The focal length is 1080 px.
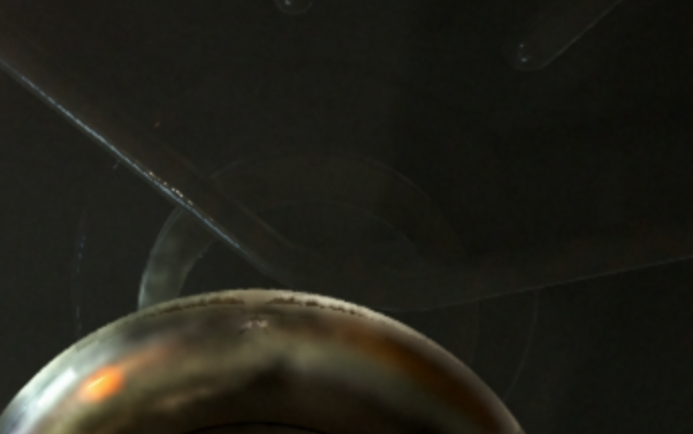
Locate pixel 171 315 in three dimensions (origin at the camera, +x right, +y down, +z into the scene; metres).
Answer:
(-0.016, 0.009, 0.099)

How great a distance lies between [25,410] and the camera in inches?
3.88

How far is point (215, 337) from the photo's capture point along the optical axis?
98 mm

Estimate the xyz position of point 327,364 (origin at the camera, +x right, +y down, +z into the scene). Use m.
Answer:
(-0.002, 0.013, 0.098)

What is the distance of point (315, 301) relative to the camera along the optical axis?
0.331ft

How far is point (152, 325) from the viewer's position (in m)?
0.099

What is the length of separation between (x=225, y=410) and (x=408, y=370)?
0.017 m

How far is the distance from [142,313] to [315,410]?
18mm

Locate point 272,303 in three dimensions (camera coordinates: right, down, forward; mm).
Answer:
(-7, 8, 100)

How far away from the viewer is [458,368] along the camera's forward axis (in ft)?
0.337

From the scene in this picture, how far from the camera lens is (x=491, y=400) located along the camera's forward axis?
10.3cm

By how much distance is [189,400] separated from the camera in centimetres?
9.7

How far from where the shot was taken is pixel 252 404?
0.097 metres

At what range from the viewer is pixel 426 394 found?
0.327ft
